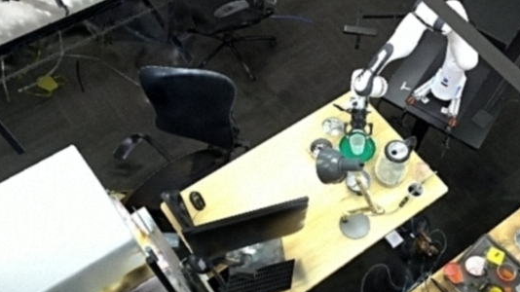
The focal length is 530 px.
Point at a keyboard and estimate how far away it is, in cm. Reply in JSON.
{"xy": [281, 273], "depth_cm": 239.3}
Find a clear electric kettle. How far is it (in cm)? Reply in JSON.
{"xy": [390, 169], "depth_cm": 248.0}
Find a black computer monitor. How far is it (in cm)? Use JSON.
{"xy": [266, 235], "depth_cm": 222.7}
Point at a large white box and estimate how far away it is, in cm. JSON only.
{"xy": [81, 250], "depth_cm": 184.4}
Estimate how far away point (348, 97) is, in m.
2.85
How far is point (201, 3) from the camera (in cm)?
344.7
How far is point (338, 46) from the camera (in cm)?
402.8
